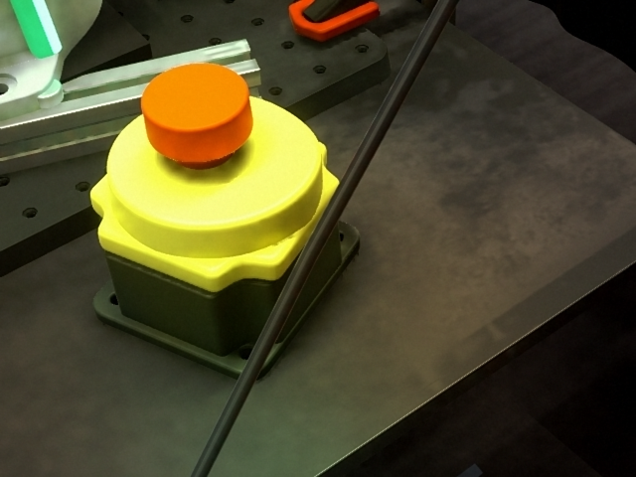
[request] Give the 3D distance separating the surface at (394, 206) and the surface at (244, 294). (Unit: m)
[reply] 0.103 meters
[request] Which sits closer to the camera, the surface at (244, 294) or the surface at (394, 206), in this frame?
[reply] the surface at (244, 294)
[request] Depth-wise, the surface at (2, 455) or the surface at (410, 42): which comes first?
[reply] the surface at (2, 455)
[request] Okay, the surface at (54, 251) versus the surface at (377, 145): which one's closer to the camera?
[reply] the surface at (377, 145)
